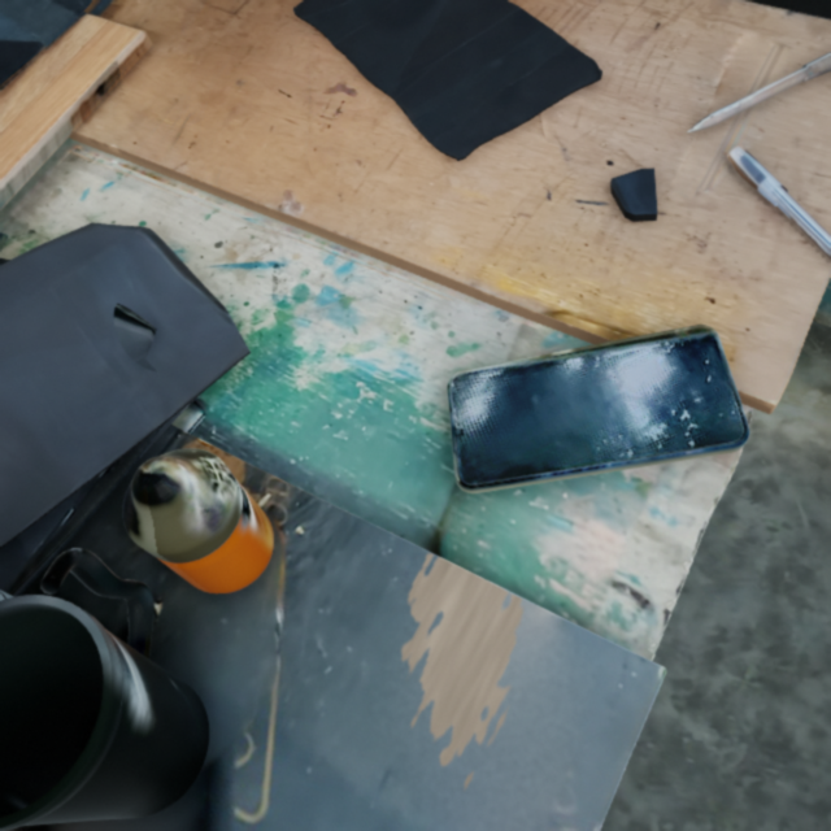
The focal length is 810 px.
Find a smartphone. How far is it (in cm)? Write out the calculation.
Position in the image: (522, 444)
Endpoints: (450, 431), (734, 385)
Apparent size = √((734 - 450)² + (431 - 385)²) = 288 px
Real size ≈ 16.0 cm
Distance = focal length · real size / apparent size = 810 · 16.0 / 288 = 45.0 cm
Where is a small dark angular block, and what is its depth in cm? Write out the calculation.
Position in the image: (642, 205)
Endpoints: (614, 197), (656, 193)
Apparent size = √((656 - 614)² + (197 - 193)²) = 42 px
Real size ≈ 2.7 cm
Distance = focal length · real size / apparent size = 810 · 2.7 / 42 = 52.1 cm
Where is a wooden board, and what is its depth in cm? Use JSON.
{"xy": [47, 114], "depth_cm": 62.8}
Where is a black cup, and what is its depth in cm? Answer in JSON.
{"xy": [126, 714], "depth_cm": 31.6}
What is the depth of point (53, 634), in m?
0.358
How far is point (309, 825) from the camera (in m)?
0.383
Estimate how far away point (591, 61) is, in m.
0.582
